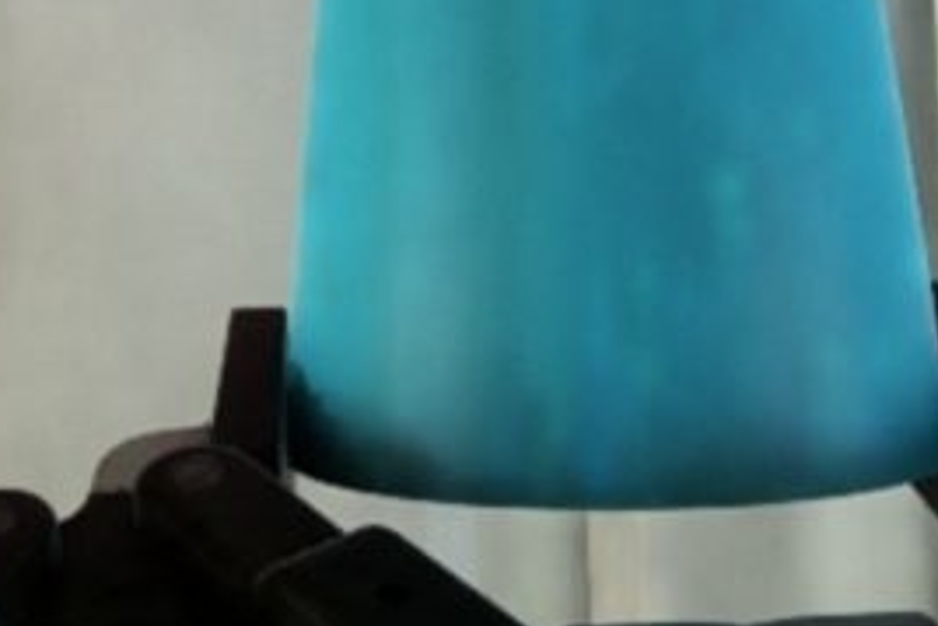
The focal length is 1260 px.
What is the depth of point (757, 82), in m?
0.12
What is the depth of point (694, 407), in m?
0.11
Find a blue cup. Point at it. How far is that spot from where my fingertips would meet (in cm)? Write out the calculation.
Where the fingertips would meet: at (564, 332), depth ≈ 17.2 cm
Blue cup: at (540, 208), depth ≈ 11.8 cm
Forward = object depth - fingertip depth = 11.8 - 17.2 = -5.4 cm
Right of the fingertips ≈ -1.2 cm
Down from the fingertips ≈ -1.5 cm
Total distance = √(forward² + right² + down²) = √((-5.4)² + (-1.2)² + (-1.5)²) = 5.7 cm
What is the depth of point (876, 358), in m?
0.12
